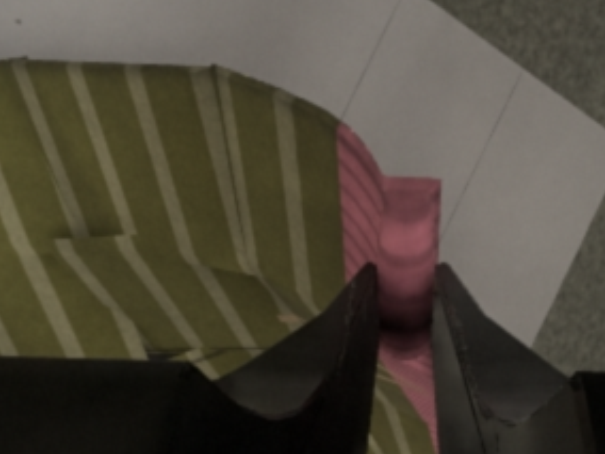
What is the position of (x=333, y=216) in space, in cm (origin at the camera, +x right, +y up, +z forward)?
(0.9, 0.3, 18.6)

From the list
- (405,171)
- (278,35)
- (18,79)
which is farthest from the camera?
(405,171)

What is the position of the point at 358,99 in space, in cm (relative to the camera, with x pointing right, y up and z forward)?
(3.1, 6.8, 36.0)

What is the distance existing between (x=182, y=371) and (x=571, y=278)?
130.9cm

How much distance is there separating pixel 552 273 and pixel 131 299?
27.2cm

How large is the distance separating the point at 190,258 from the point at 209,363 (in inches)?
3.20

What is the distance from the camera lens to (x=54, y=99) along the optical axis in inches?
9.84

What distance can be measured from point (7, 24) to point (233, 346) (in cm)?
16.6

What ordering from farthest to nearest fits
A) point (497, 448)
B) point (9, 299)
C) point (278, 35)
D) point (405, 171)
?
point (405, 171)
point (278, 35)
point (9, 299)
point (497, 448)

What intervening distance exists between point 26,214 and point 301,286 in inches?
4.97

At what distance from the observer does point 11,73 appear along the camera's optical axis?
0.839 feet

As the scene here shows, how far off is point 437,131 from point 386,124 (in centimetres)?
3.3

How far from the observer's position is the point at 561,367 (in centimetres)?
127.2

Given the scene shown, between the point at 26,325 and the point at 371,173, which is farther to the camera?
the point at 26,325

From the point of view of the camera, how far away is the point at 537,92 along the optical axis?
0.397 metres

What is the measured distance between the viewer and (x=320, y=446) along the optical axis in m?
0.078

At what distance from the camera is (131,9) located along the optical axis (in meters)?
0.316

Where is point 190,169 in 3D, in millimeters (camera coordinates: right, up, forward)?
(-37, 19, 234)

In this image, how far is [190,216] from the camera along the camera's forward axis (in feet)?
0.807

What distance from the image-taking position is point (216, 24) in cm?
32.9

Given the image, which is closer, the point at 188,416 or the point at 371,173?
the point at 188,416

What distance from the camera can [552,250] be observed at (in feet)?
1.397

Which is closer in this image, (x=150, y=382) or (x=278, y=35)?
(x=150, y=382)
